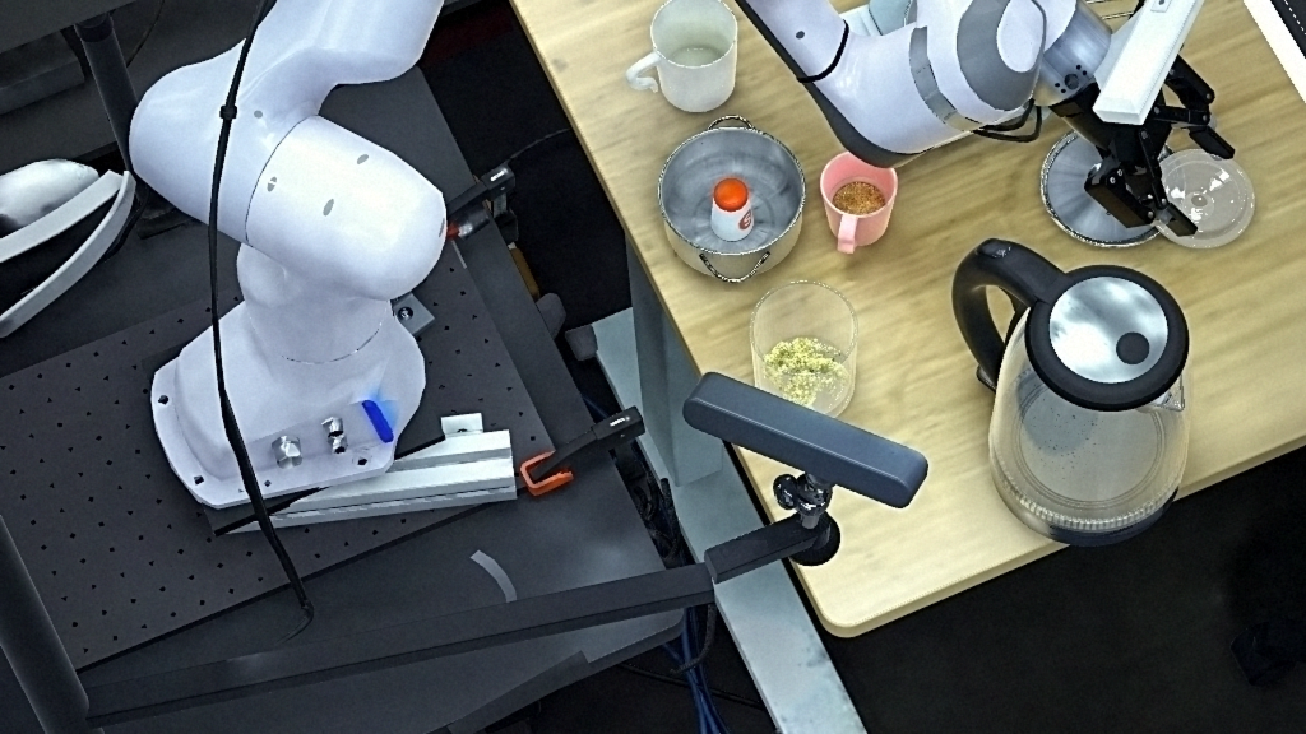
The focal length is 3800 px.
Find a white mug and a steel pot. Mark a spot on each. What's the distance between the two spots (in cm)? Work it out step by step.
White mug: at (705, 70), depth ≈ 314.9 cm
Steel pot: at (686, 182), depth ≈ 318.2 cm
Difference in the image plane ≈ 9.3 cm
Depth difference = 318.2 − 314.9 = 3.3 cm
Total distance = √(difference in the image plane² + depth difference²) = √(9.3² + 3.3²) = 9.9 cm
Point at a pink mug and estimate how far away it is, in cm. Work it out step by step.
Location: (834, 170)
Edge pixels: (822, 195), (890, 214)
Size in pixels = √((890 − 822)² + (214 − 195)²) = 71 px
True size ≈ 5.8 cm
Depth = focal length × true size ÷ size in pixels = 3800 × 5.8 ÷ 71 = 310.4 cm
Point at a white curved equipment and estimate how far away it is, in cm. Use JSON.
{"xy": [64, 201], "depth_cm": 319.9}
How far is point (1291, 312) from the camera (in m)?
3.11
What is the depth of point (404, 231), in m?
2.76
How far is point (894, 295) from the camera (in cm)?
313.3
